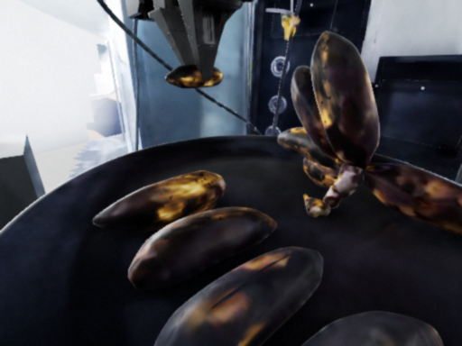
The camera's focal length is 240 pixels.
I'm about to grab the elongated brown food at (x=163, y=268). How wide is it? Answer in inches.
Around 1.0 in.
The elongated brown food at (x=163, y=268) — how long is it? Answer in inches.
Around 2.8 in.
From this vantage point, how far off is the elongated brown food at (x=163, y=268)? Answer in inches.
Around 4.1 in.
